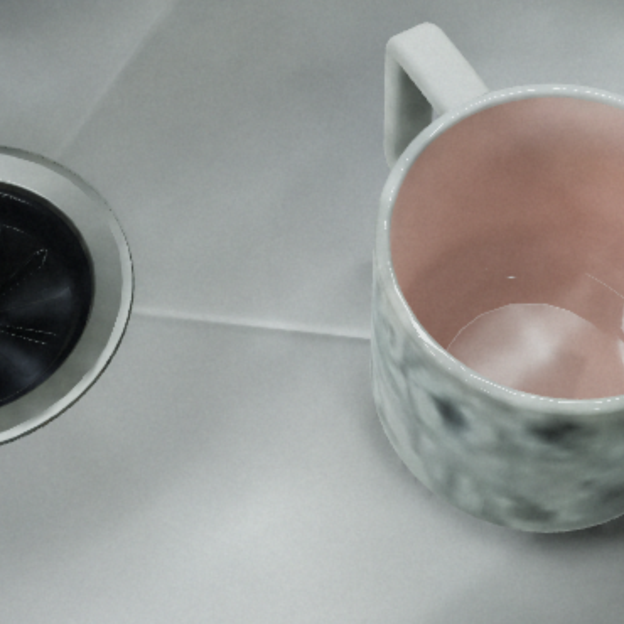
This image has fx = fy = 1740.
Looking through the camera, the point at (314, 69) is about 60.5 centimetres away.
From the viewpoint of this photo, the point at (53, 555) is 52.1 centimetres away.
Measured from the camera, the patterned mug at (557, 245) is 54.9 centimetres away.
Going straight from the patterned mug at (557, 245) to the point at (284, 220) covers 9.1 centimetres.
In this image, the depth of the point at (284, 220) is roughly 57.7 centimetres.
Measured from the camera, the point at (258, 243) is 57.3 centimetres away.
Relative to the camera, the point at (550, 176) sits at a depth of 51.9 centimetres.
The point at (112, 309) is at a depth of 56.2 centimetres.
